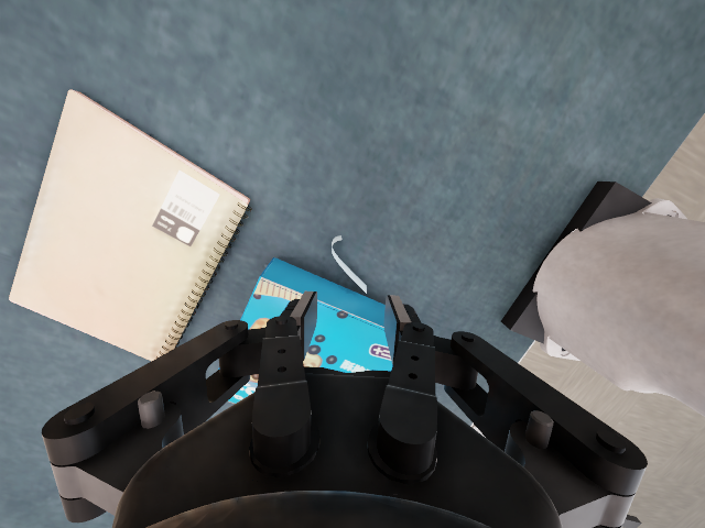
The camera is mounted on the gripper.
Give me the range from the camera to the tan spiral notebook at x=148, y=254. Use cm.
25.5 cm
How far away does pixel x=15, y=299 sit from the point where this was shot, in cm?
26.2 cm
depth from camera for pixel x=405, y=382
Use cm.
7.1 cm
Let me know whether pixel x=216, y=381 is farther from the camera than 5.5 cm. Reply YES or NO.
YES
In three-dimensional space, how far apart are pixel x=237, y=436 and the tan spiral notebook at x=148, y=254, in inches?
10.3 in
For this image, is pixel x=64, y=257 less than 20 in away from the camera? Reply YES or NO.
YES
